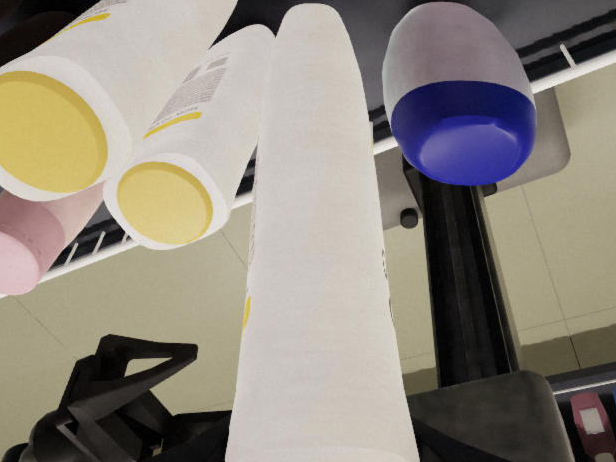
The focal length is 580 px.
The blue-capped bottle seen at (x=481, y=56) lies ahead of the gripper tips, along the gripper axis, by 14.2 cm.
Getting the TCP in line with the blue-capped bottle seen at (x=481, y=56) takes 7.6 cm to the right and 10.1 cm up.
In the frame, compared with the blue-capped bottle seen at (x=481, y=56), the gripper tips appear lower.
